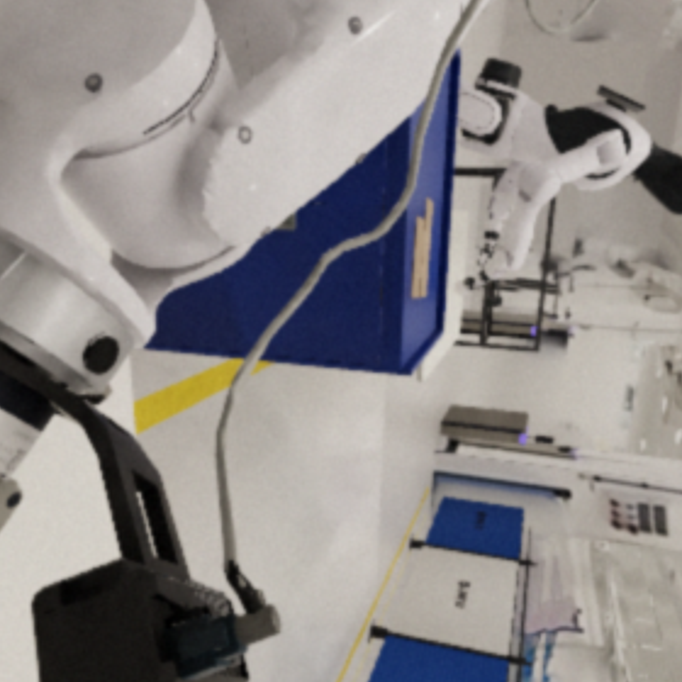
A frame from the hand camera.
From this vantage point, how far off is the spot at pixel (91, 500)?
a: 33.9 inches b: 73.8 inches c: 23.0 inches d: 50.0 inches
c
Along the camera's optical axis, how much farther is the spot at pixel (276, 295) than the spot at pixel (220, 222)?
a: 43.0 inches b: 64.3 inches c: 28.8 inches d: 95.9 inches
a
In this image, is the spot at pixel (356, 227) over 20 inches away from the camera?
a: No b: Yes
b
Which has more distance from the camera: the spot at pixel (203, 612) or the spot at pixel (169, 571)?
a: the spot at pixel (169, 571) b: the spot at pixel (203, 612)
a
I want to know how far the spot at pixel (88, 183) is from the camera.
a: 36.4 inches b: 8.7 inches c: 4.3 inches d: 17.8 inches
b
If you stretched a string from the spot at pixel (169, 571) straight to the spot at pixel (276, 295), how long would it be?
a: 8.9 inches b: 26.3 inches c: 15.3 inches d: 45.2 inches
d
